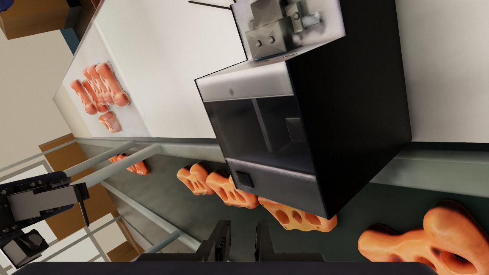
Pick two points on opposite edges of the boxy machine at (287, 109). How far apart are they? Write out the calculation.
Real size ~ 18.6 cm
Endpoints: (208, 119), (406, 95)
Size in pixels = sqrt((406 - 208)**2 + (119 - 95)**2) = 199 px
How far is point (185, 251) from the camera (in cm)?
142.2
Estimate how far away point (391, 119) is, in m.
0.265
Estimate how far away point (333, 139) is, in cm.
21.3
